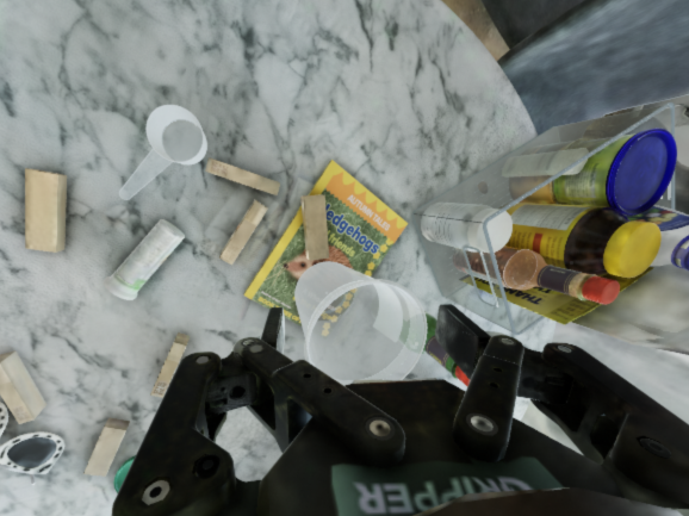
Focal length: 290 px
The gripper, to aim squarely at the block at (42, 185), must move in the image up.
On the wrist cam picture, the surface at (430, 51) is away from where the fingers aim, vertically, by 214 mm up.
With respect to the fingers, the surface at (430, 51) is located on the right.
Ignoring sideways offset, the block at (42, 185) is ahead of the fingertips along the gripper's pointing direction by 141 mm.
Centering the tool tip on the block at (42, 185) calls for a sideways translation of 272 mm to the left.
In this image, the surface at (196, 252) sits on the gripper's left.
